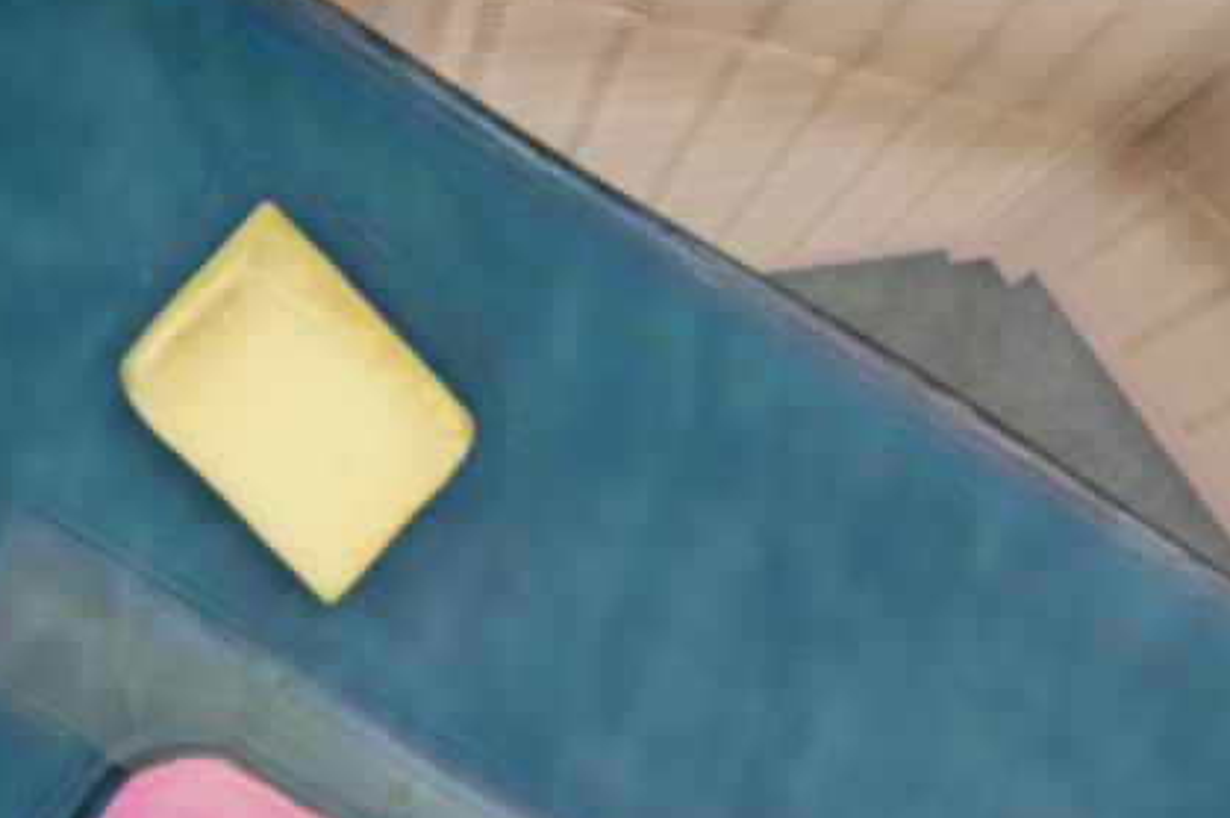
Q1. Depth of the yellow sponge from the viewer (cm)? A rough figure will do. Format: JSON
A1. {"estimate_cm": 64}

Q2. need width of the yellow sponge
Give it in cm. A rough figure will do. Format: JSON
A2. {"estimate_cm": 11}

